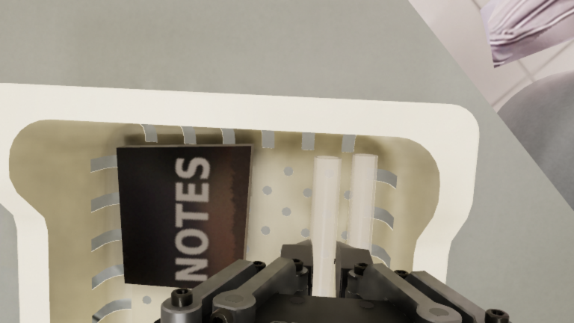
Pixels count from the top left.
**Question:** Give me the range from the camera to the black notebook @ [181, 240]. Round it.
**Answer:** About 0.25 m from the camera.

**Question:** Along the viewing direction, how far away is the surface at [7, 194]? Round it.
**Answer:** Around 0.19 m.

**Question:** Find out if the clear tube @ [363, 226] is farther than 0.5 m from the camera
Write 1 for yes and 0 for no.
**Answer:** 0

